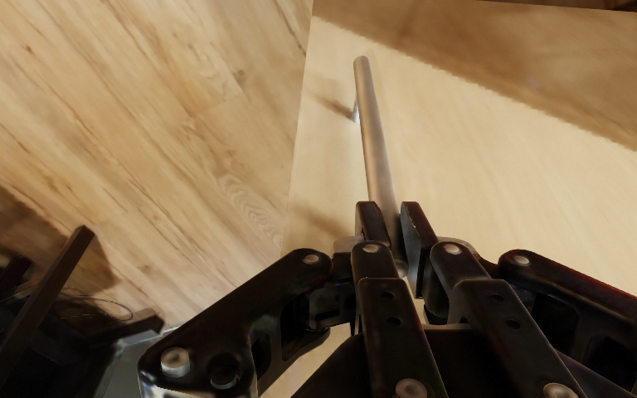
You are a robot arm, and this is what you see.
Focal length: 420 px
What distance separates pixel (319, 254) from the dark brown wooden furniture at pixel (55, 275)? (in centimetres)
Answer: 98.2
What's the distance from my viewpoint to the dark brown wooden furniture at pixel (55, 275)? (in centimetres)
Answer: 90.6
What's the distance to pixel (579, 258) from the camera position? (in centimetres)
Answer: 20.4
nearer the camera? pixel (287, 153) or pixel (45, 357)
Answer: pixel (287, 153)
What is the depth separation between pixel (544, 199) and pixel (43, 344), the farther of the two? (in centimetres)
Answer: 96.6
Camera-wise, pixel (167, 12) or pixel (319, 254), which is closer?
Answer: pixel (319, 254)
